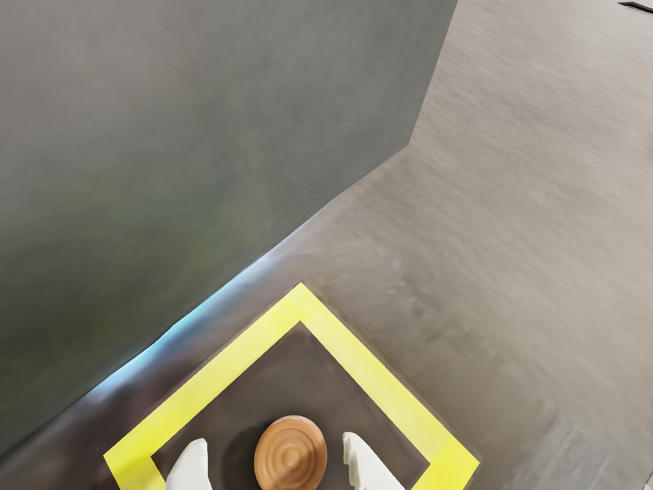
Query: what's the real distance the brown round wooden block @ <287, 453> to the surface at <539, 340>
Result: Straight line: 15.0 cm.
Query: Could you tell me how far apart the surface at <88, 283> and the surface at <609, 173> really are?
Result: roughly 32.2 cm
Query: For this photo, is the brown round wooden block @ <287, 453> or the surface at <555, 200> closer to the camera?
Result: Pretty sure it's the brown round wooden block @ <287, 453>.
Query: Q: distance between the surface at <539, 110> and the surface at <652, 198>?
Result: I get 10.2 cm.
Query: Estimate depth: the surface at <539, 110>.
Result: I'd say 25.7 cm.
Query: Which one is closer up, the surface at <88, 283> or the surface at <539, 340>?
Result: The closer one is the surface at <88, 283>.
